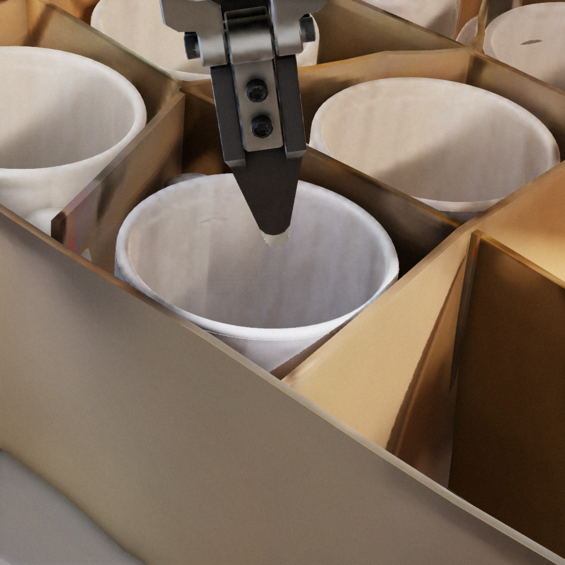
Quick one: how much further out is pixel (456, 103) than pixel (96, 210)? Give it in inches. 3.1 inches
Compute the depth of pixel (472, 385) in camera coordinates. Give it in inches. 20.4 inches
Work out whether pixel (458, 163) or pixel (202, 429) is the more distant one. pixel (458, 163)
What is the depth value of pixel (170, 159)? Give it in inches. 21.4 inches
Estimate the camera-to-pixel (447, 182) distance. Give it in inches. 23.5 inches
